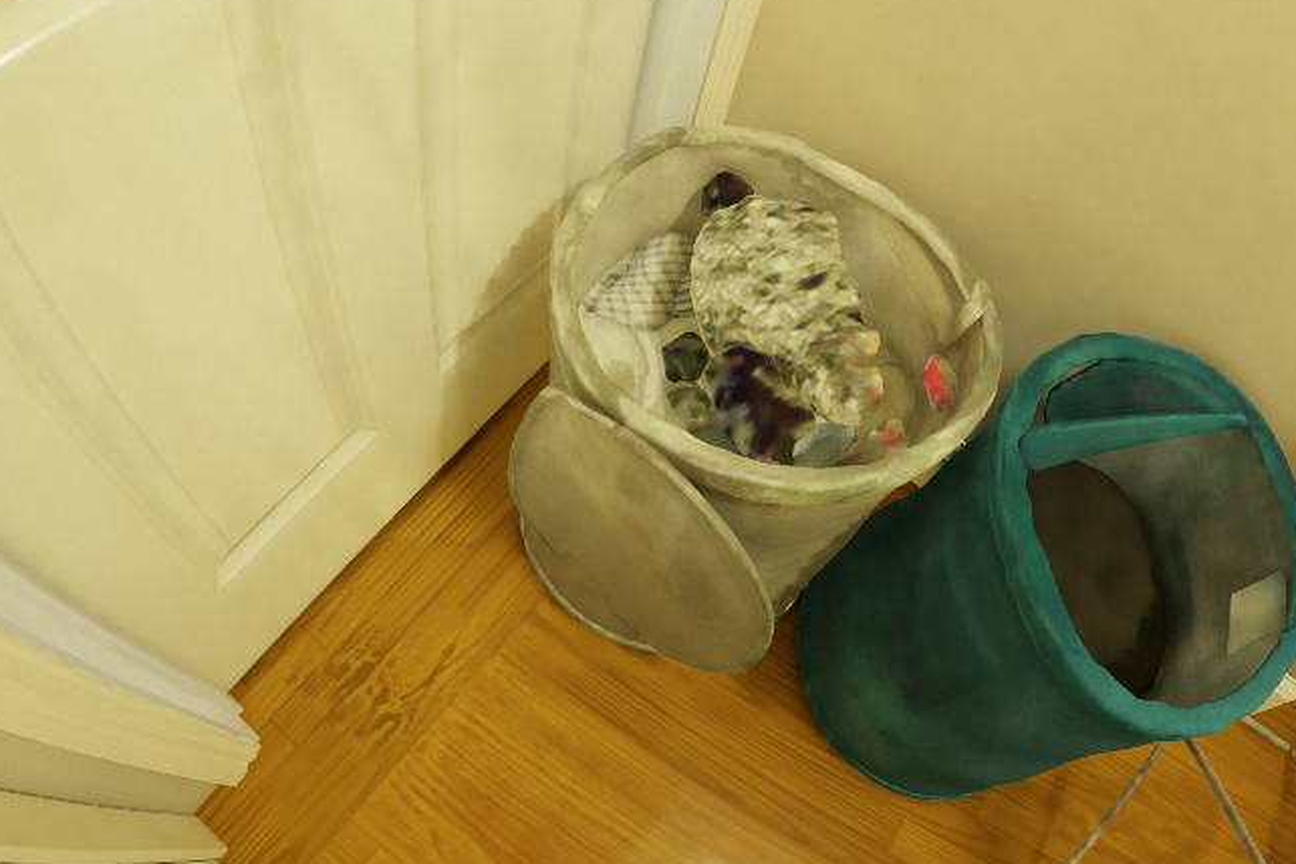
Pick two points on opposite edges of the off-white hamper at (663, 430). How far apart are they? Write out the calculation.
Real span ≈ 61.7 cm
Edges: (536, 568), (888, 189)
Apparent span = √((888 − 536)² + (568 − 189)²) = 517 px
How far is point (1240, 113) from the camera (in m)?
0.546
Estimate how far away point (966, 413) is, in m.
0.630
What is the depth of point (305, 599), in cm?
83.4
